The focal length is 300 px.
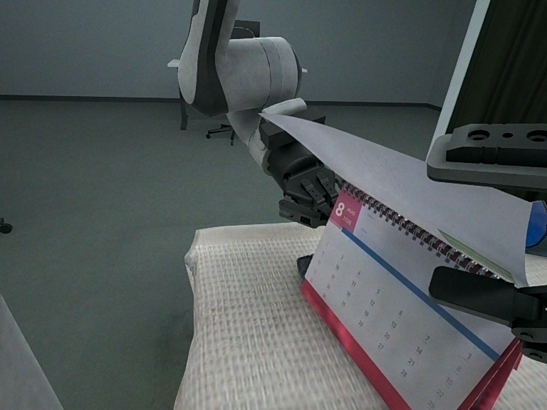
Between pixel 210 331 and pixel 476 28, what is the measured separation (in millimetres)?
1010

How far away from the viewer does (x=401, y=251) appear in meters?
0.279

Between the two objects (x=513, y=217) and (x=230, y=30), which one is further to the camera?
(x=230, y=30)

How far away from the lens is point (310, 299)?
0.387m

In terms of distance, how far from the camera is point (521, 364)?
327 mm

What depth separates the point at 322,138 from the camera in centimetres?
21.6

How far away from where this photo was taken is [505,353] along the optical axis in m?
0.206

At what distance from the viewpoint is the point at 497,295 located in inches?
6.12

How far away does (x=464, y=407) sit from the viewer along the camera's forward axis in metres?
0.226

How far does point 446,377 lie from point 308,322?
157 mm

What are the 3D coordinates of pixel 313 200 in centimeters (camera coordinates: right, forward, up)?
(5.5, 40.3, 0.6)

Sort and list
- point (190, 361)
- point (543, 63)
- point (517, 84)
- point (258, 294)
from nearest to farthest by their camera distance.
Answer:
1. point (190, 361)
2. point (258, 294)
3. point (543, 63)
4. point (517, 84)

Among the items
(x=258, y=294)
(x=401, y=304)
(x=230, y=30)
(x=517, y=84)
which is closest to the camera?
(x=401, y=304)

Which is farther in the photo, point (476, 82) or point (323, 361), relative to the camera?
point (476, 82)

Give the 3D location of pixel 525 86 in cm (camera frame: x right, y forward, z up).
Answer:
(67.5, 79.2, 31.7)

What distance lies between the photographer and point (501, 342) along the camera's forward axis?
0.684 ft

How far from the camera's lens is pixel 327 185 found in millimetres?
415

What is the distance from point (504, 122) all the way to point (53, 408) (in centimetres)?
109.1

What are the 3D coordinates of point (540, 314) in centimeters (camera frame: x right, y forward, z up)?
(13.2, 14.6, -5.4)

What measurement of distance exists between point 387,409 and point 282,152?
1.059 feet

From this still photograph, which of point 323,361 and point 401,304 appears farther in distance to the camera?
point 323,361

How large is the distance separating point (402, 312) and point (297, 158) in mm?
235

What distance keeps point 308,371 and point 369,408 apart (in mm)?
63
